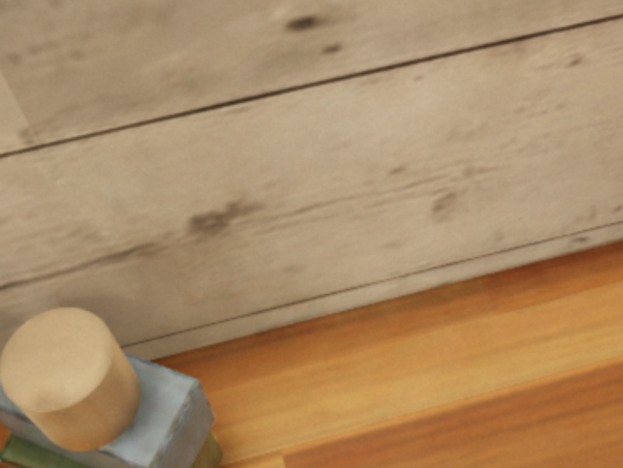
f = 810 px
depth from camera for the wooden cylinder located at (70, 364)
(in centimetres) Measured from the camera, the wooden cylinder located at (70, 364) is 20.5 centimetres away.
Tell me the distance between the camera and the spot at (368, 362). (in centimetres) The estimated depth of the spot at (368, 362) from the camera is 29.5 centimetres.
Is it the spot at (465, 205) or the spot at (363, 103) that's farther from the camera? Ranking the spot at (465, 205) and the spot at (363, 103) by depth, the farther comes out as the spot at (465, 205).
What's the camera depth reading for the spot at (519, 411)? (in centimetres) The camera is separated from the spot at (519, 411) by 28.0 centimetres.
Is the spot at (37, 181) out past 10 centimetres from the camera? yes
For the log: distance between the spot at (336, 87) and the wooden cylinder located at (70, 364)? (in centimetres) The 3D distance between the spot at (336, 87) and the wooden cylinder located at (70, 364) comes to 9.8 centimetres.
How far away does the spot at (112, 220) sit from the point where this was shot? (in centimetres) The photo places the spot at (112, 220) at a depth of 23.2 centimetres.
